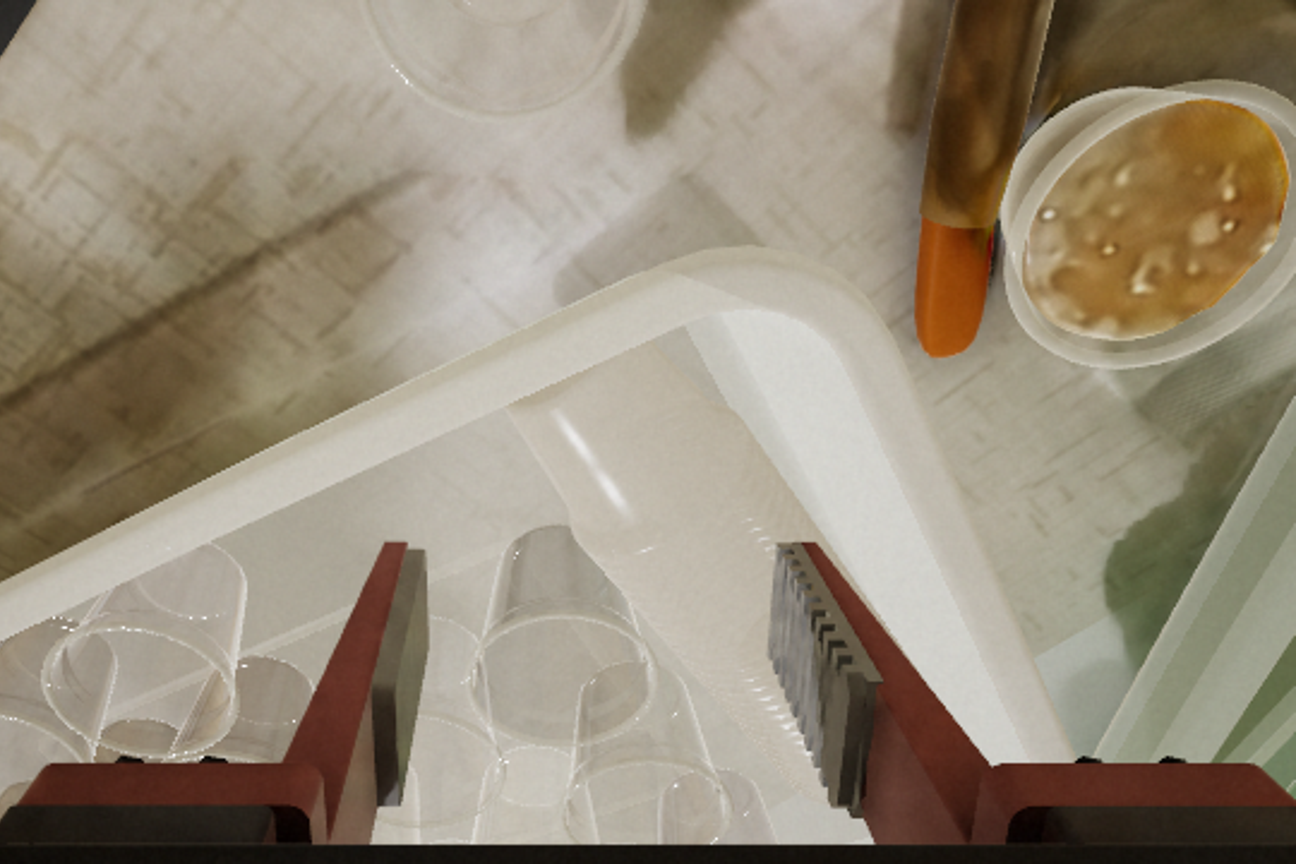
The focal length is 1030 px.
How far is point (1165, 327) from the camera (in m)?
0.21
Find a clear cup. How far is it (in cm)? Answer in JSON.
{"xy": [111, 668], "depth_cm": 25.8}
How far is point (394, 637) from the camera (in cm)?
13.7
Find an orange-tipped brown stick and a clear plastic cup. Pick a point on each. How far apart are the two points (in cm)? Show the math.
Orange-tipped brown stick: pixel (958, 154), depth ≈ 19.7 cm
Clear plastic cup: pixel (589, 644), depth ≈ 26.7 cm
Gap in the image plane ≈ 12.6 cm
Depth gap = 26.7 - 19.7 = 7.0 cm
Straight-line distance = √(gap in the image plane² + depth gap²) = √(12.6² + 7.0²) = 14.4 cm
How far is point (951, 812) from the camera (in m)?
0.10
